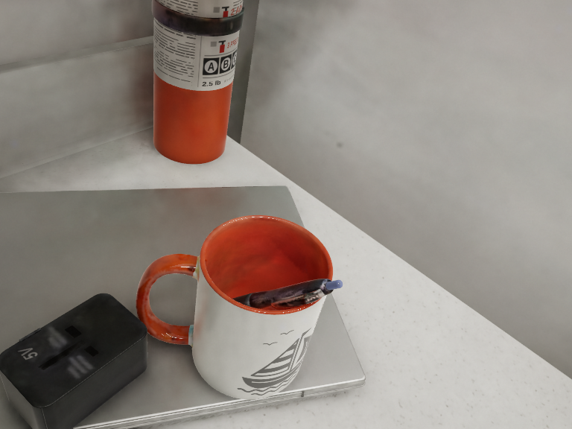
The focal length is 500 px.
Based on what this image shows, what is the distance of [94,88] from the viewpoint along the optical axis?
20.36 inches

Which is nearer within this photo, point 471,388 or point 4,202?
point 471,388

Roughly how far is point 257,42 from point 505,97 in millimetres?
303

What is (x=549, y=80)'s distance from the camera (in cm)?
40.7

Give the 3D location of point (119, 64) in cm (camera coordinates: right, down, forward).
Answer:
(-17.3, -15.6, 52.4)

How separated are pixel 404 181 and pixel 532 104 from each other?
6.23 inches

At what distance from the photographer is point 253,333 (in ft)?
0.943

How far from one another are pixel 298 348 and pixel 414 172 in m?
0.284

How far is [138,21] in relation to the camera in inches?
20.85

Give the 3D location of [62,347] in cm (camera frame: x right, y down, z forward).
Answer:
(-13.3, 7.9, 30.1)

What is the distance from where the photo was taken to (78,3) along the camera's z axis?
47.1 cm

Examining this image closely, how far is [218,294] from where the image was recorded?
280mm

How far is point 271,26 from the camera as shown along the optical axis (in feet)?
1.903

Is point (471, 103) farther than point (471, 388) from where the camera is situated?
Yes

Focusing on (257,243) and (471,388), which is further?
(471,388)

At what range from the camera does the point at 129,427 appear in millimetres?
317

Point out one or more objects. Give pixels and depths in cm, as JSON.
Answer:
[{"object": "red fire extinguisher", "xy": [189, 42], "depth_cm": 46.4}, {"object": "black box", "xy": [90, 351], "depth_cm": 30.1}, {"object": "black pen", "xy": [290, 293], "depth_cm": 29.4}]
